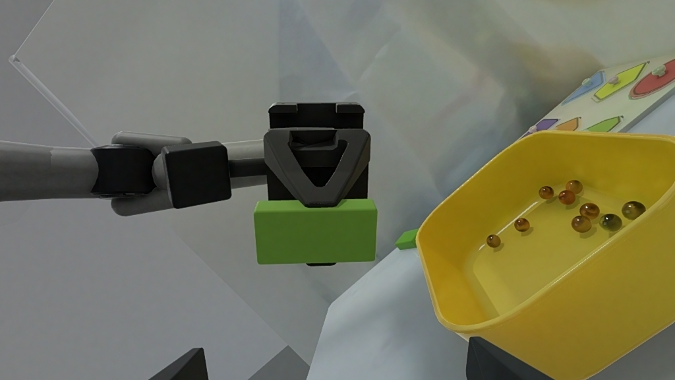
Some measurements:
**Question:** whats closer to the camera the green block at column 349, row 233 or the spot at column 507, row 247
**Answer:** green block at column 349, row 233

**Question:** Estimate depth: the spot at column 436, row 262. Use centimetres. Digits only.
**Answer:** 32.8

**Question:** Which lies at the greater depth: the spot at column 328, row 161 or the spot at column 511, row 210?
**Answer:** spot at column 511, row 210

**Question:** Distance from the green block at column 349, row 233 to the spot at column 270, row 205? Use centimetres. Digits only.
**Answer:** 4.0

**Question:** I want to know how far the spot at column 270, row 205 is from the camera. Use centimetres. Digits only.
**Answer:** 17.7

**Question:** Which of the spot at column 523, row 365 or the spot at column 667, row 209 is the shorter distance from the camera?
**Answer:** spot at column 523, row 365

